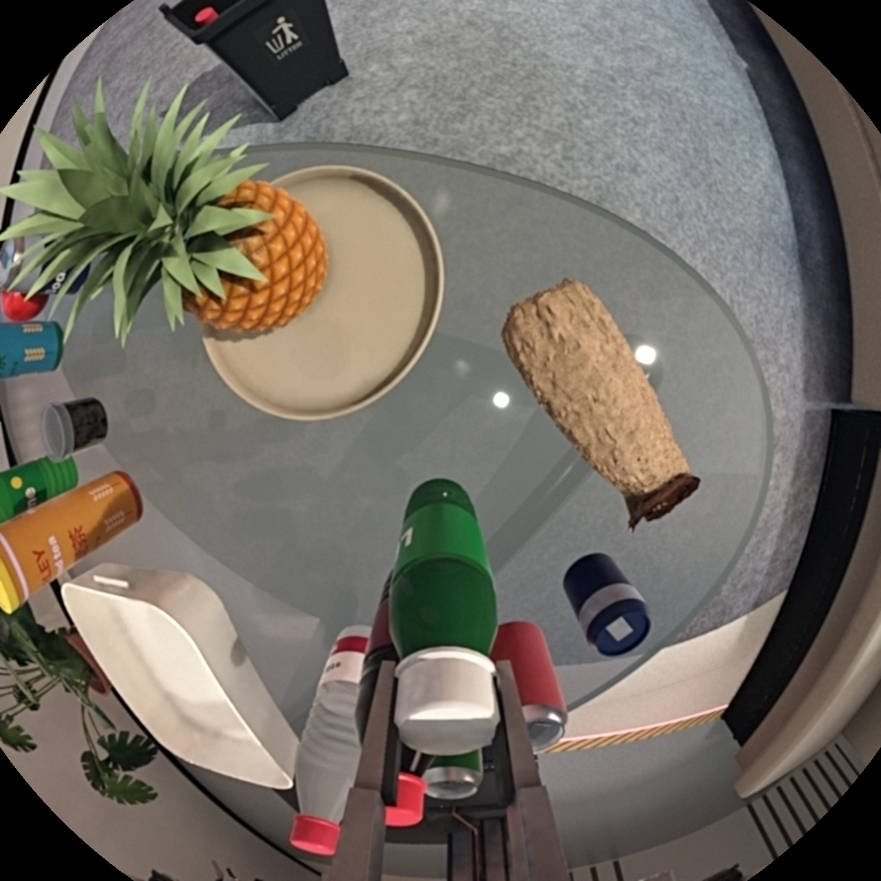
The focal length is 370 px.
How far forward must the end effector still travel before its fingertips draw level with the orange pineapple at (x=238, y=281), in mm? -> Estimated 97 millimetres.
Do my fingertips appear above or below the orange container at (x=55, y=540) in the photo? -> The fingertips appear below the orange container at (x=55, y=540) in the photo.
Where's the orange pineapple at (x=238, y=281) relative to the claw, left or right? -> Hmm, left.
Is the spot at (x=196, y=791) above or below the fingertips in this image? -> The spot at (x=196, y=791) appears below the fingertips in the image.
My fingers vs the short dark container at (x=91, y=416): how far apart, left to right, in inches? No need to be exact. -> Probably 14 inches to the left.
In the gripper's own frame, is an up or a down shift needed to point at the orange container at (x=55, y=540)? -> It's down in the gripper's frame.
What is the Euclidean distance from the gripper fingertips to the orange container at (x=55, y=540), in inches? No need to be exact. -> About 13 inches from the orange container at (x=55, y=540).
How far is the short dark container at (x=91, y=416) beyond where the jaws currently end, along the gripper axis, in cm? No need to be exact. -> 18 centimetres from the fingertips.
